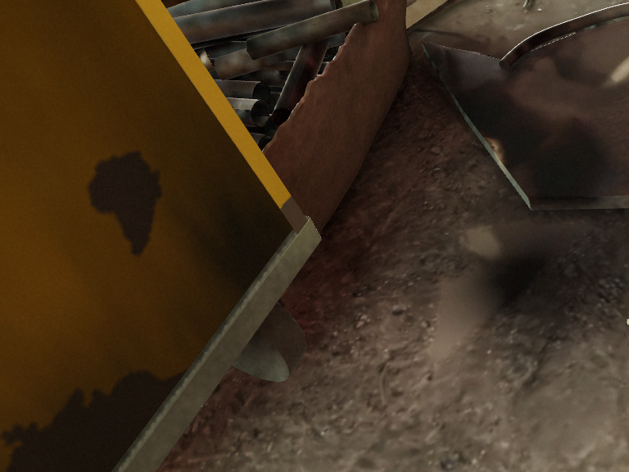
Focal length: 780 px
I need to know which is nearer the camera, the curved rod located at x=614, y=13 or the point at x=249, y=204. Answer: Going with the point at x=249, y=204.
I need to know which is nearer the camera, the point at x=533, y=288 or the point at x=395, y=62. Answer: Going with the point at x=533, y=288.
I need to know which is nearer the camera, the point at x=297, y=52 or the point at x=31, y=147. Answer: Going with the point at x=31, y=147.
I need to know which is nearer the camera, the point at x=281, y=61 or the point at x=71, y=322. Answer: Going with the point at x=71, y=322.
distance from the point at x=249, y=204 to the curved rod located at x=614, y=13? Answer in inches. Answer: That's roughly 18.3 inches.
